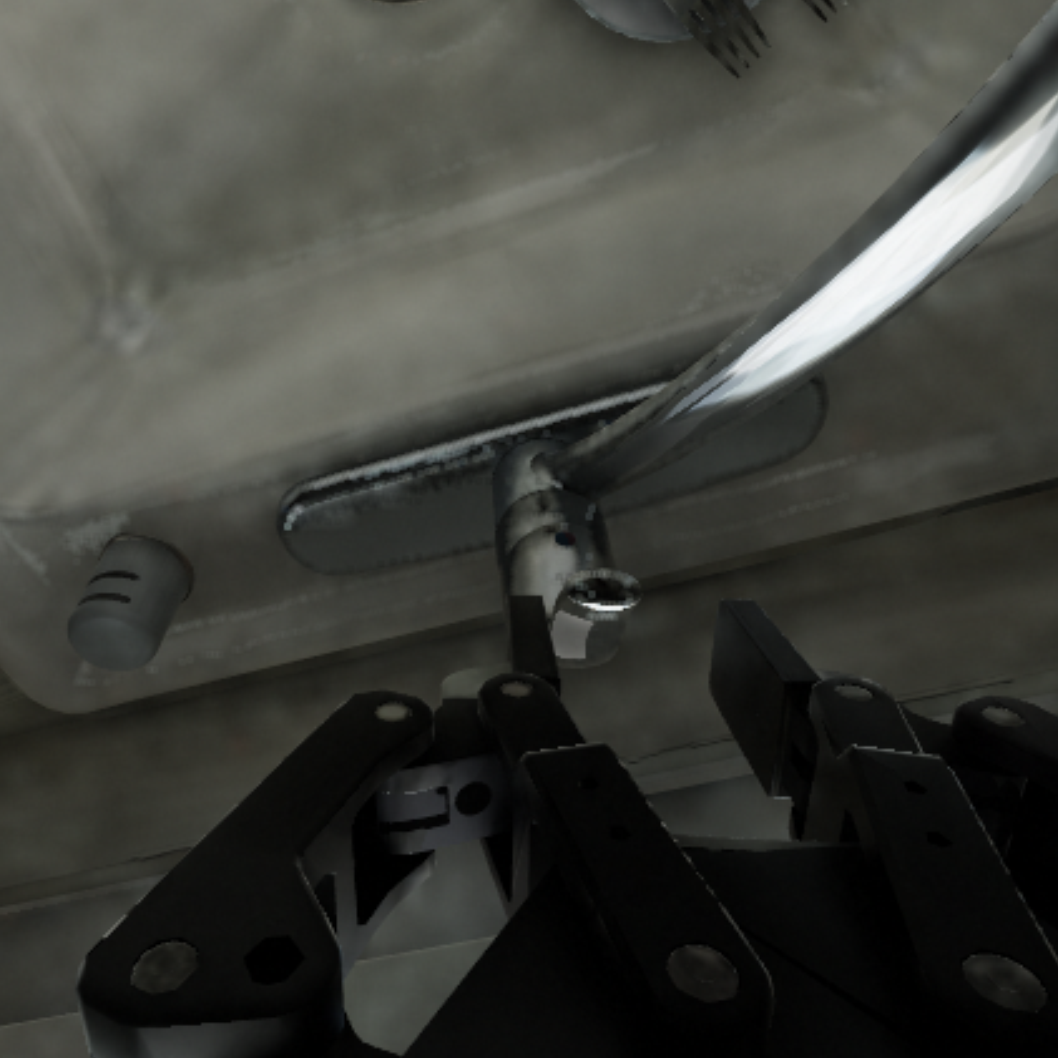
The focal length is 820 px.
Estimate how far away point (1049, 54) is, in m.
0.162
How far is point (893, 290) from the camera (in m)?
0.202
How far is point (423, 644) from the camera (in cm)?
45.7
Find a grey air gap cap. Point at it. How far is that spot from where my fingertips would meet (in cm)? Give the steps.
Where the fingertips would meet: at (627, 640), depth: about 17.0 cm
Grey air gap cap: at (106, 634), depth: about 36.4 cm
Forward = object depth - fingertip depth = 36.4 - 17.0 = 19.4 cm
Right of the fingertips: about -19.3 cm
Down from the fingertips: about 1.6 cm
Straight-line distance = sqrt(forward^2 + right^2 + down^2) = sqrt(19.4^2 + (-19.3)^2 + 1.6^2) = 27.4 cm
